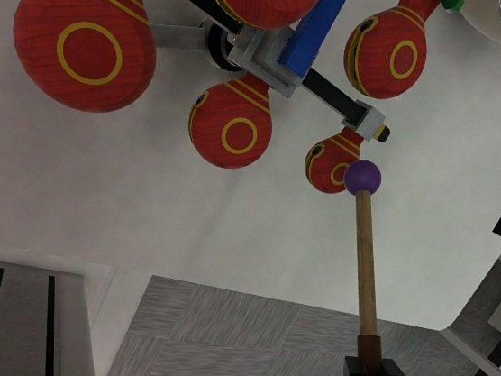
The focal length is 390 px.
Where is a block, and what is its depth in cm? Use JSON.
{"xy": [241, 110], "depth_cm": 19.8}
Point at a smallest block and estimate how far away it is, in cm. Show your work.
Position in the image: (342, 147)
Opposite edges: (316, 189), (365, 102)
Apparent span = √((365 − 316)² + (189 − 102)²) = 100 px
True span ≈ 6.1 cm
Distance from the camera = focal length × true span ÷ apparent span = 390 × 6.1 ÷ 100 = 23.8 cm
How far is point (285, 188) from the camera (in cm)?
39.5
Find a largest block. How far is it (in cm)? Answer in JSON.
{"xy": [81, 47], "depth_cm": 15.5}
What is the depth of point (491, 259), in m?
0.64
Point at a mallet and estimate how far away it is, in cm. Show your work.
Position in the image: (357, 184)
Opposite edges: (362, 159), (362, 363)
Apparent span = 363 − 159 = 204 px
True span ≈ 10.8 cm
Distance from the camera = focal length × true span ÷ apparent span = 390 × 10.8 ÷ 204 = 20.6 cm
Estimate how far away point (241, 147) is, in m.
0.21
